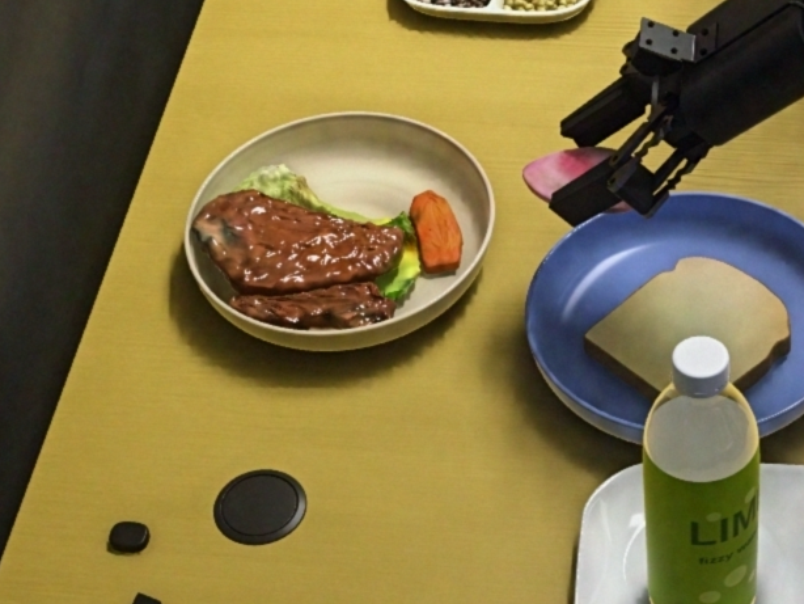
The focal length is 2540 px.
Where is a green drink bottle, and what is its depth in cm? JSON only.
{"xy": [697, 446], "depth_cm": 134.8}
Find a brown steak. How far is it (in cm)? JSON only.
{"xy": [254, 244], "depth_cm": 167.9}
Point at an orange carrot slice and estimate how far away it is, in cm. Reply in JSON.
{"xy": [438, 223], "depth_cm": 170.7}
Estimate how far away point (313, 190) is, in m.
1.758
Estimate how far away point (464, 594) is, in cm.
150.3
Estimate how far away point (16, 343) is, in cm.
176.7
